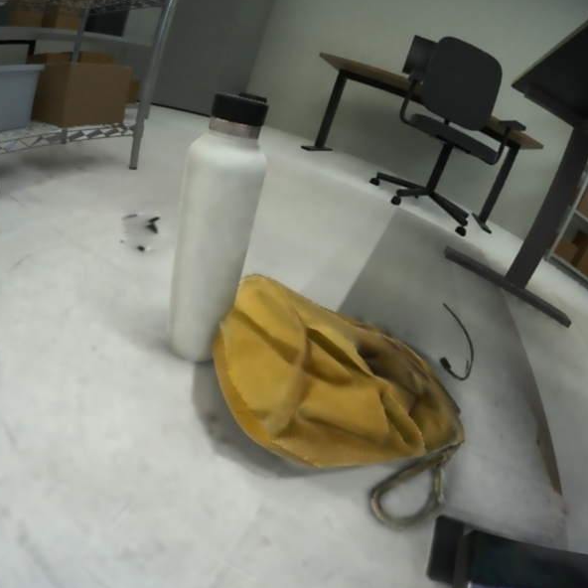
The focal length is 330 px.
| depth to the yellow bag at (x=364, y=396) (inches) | 11.4 |
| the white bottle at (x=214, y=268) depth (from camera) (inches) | 11.5 |
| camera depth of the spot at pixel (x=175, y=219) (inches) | 25.6 |
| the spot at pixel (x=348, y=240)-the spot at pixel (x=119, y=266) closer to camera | spot at pixel (x=119, y=266) |
